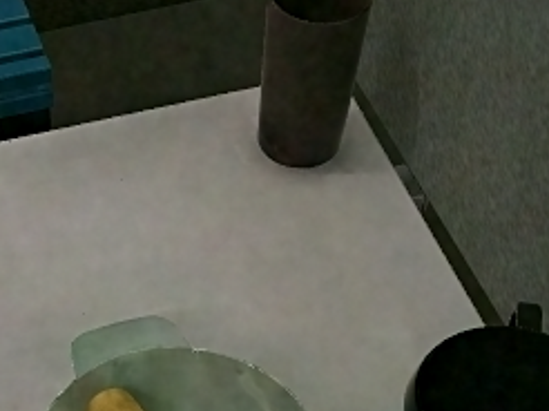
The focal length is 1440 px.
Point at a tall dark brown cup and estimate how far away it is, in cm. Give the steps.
Position in the image: (335, 18)
Endpoints: (263, 61), (356, 68)
Size in the image = sqrt((356 - 263)**2 + (68 - 61)**2) = 93 px
Actual size ~ 7.0 cm
Distance from the camera = focal length * actual size / size in the image = 1440 * 7.0 / 93 = 108.4 cm
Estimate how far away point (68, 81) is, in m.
2.10
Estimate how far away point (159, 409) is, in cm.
96.5
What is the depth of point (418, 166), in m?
1.14
